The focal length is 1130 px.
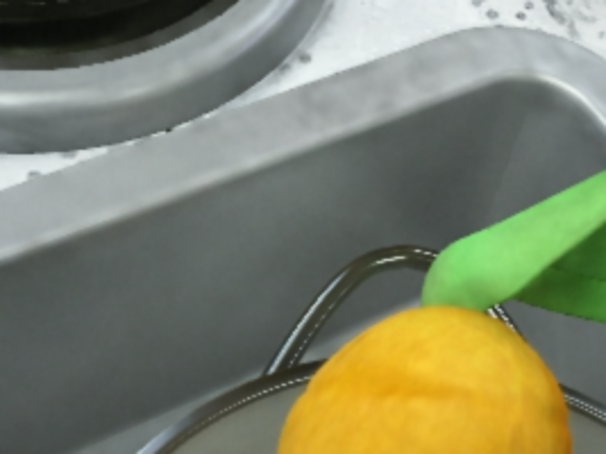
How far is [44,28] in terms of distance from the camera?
0.703 feet

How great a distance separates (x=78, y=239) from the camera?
0.678ft

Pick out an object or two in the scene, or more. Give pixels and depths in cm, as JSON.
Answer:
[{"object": "carrot plushy", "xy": [416, 389], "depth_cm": 14.8}]

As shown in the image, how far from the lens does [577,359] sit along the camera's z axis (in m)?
0.262

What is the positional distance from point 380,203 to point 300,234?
0.78 inches

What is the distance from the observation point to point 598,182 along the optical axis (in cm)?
16.5

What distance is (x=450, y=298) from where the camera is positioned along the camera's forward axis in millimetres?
170

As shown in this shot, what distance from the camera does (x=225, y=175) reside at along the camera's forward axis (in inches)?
8.55

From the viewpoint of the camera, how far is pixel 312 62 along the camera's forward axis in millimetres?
240

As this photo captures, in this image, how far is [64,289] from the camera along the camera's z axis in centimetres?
21.4

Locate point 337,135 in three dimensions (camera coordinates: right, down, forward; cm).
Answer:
(0.7, -1.8, 22.6)

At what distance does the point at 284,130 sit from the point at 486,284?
0.071 m

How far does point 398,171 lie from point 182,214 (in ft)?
0.171

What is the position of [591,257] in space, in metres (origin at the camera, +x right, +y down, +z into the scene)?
(0.045, 0.005, 0.182)
